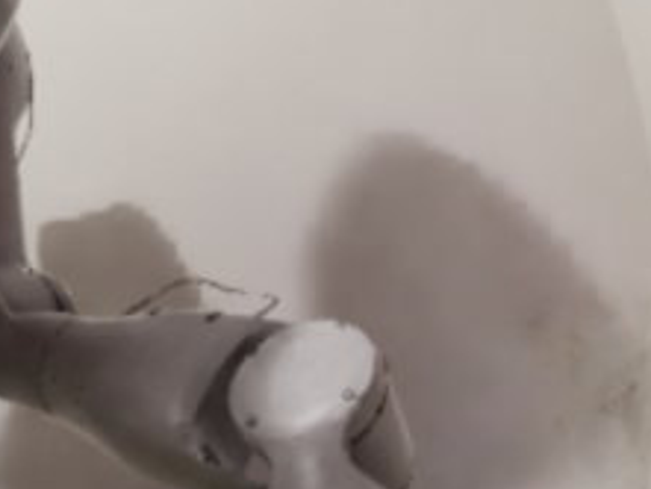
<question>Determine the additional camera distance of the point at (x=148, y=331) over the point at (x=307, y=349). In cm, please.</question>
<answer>5.6 centimeters</answer>
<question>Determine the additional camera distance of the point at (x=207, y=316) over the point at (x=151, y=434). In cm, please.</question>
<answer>5.7 centimeters</answer>
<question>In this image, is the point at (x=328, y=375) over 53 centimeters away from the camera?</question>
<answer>nope</answer>
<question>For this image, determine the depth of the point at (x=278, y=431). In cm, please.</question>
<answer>22.8 centimeters</answer>
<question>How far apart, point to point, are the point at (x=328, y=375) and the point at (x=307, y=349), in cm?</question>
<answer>2.3 centimeters</answer>
